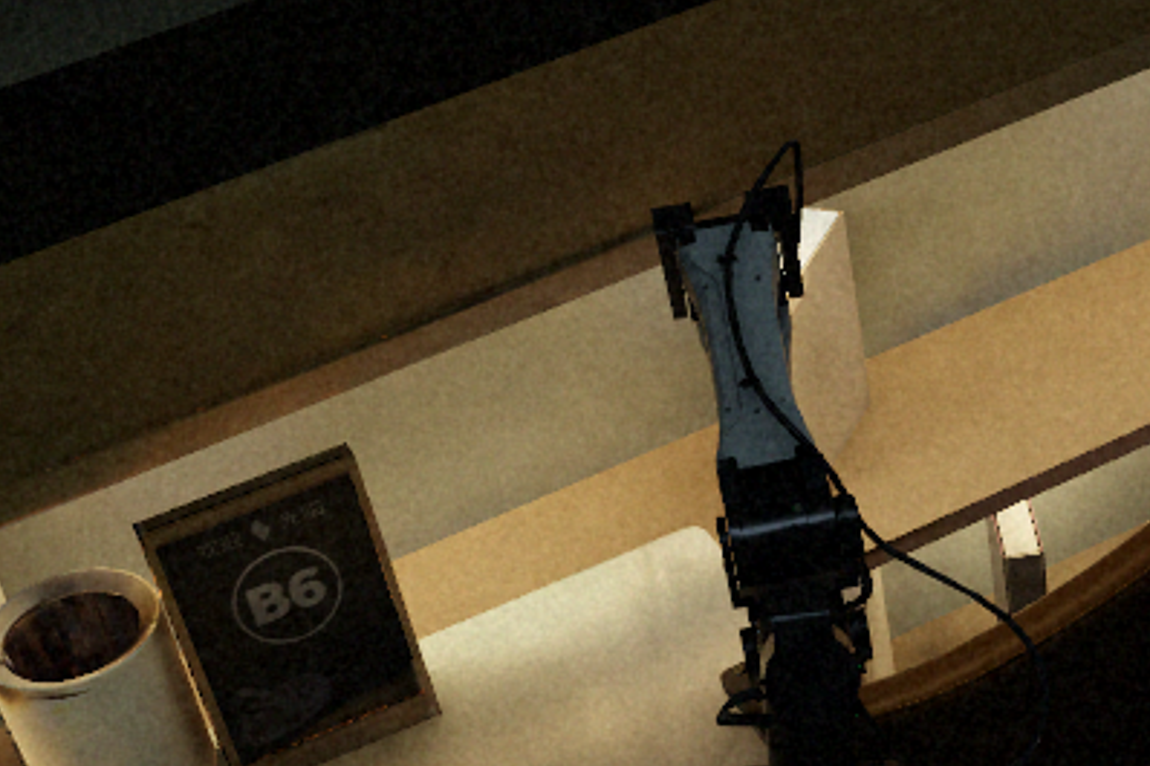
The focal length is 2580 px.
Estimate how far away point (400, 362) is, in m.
1.897
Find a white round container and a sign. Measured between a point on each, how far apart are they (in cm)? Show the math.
White round container: at (73, 651), depth ≈ 192.0 cm
Sign: at (307, 530), depth ≈ 184.3 cm
Gap across the image ≈ 21.0 cm
Depth gap = 192.0 - 184.3 = 7.7 cm
Straight-line distance = sqrt(gap across the image^2 + depth gap^2) = sqrt(21.0^2 + 7.7^2) = 22.4 cm
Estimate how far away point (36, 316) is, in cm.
173.7
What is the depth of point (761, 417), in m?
1.592
